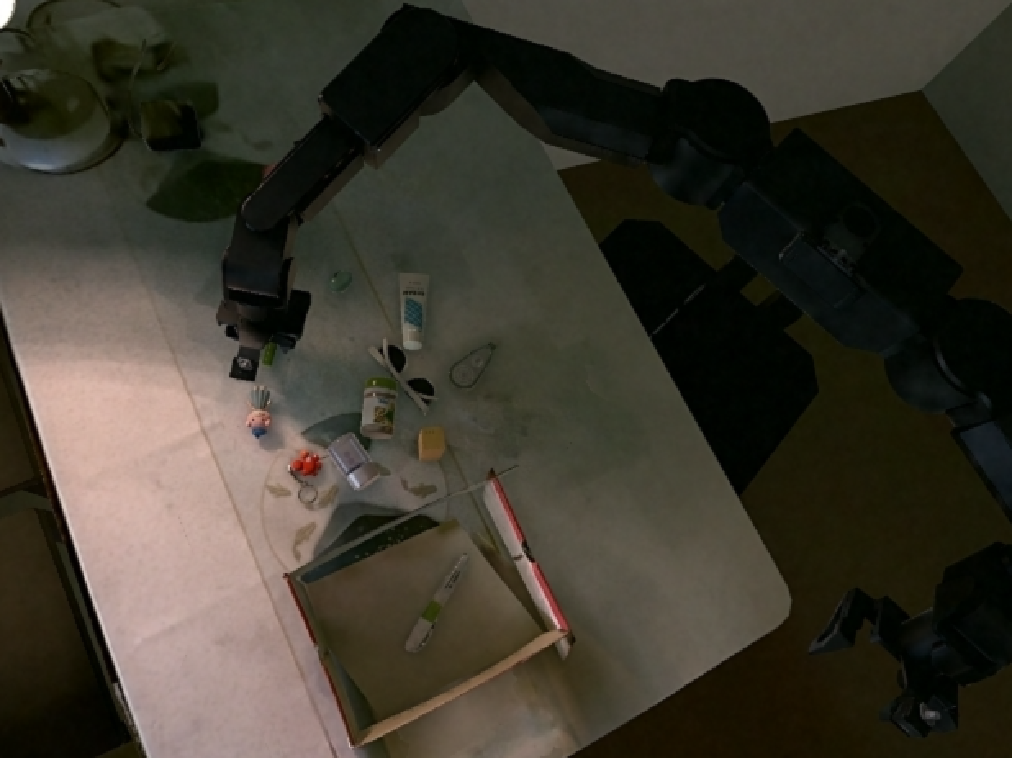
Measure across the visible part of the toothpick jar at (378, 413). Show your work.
True span ≈ 6.6 cm
Endpoints: (376, 438), (381, 388)
Span in pixels = √((381 - 376)² + (438 - 388)²) = 50 px
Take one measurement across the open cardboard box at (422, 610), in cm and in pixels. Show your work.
True span ≈ 27.8 cm
Endpoints: (319, 657), (535, 560)
Span in pixels = √((535 - 319)² + (657 - 560)²) = 237 px
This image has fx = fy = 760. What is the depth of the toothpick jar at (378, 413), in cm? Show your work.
Distance from the camera = focal length · true span / span in pixels = 760 · 6.6 / 50 = 100.3 cm
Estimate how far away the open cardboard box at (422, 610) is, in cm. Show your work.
Distance from the camera = focal length · true span / span in pixels = 760 · 27.8 / 237 = 89.1 cm
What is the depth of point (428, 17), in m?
0.85
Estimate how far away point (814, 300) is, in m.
0.94
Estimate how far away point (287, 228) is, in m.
0.85
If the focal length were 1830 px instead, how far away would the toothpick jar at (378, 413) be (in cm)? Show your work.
Distance from the camera = focal length · true span / span in pixels = 1830 · 6.6 / 50 = 241.6 cm
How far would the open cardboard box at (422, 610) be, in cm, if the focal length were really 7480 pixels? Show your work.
Distance from the camera = focal length · true span / span in pixels = 7480 · 27.8 / 237 = 877.4 cm
